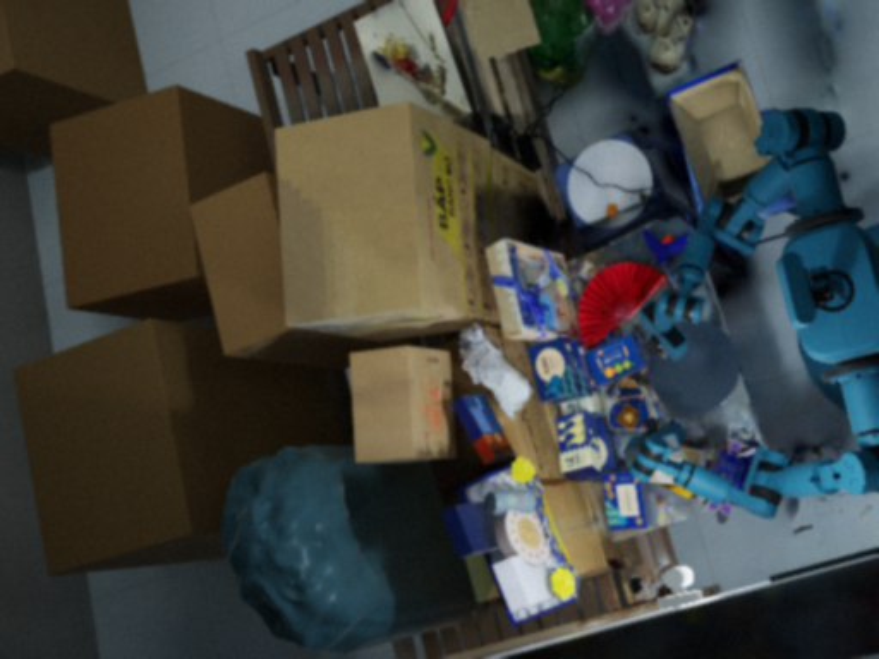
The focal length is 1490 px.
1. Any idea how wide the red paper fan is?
about 0.16 metres
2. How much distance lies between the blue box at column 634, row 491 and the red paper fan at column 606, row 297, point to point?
about 0.53 metres
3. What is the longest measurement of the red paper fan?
about 0.26 metres
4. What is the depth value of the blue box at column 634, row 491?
about 3.91 metres
